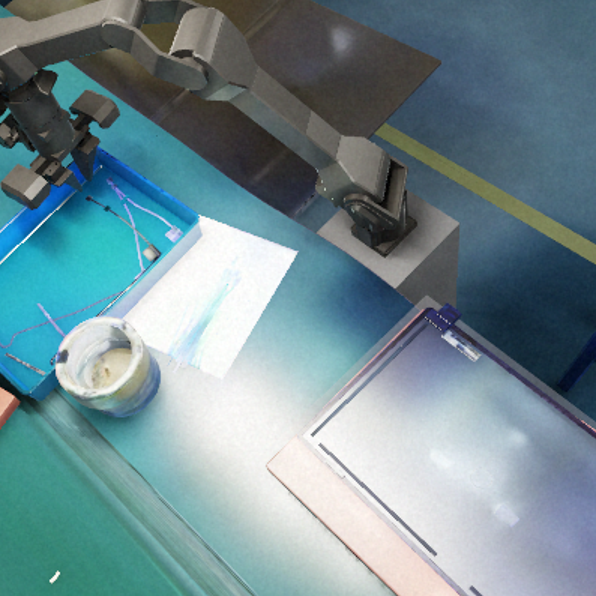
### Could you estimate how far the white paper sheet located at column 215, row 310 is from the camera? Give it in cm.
104.2 centimetres

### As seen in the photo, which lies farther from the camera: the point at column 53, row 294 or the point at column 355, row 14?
the point at column 355, row 14

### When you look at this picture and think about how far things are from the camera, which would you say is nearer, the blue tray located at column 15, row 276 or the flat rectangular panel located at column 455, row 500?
the flat rectangular panel

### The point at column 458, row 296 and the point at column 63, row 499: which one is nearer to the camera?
the point at column 63, row 499

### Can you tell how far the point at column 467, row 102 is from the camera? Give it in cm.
209.6 centimetres

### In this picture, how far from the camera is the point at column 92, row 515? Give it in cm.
93.5 centimetres

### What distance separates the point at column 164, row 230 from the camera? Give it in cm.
111.6 centimetres

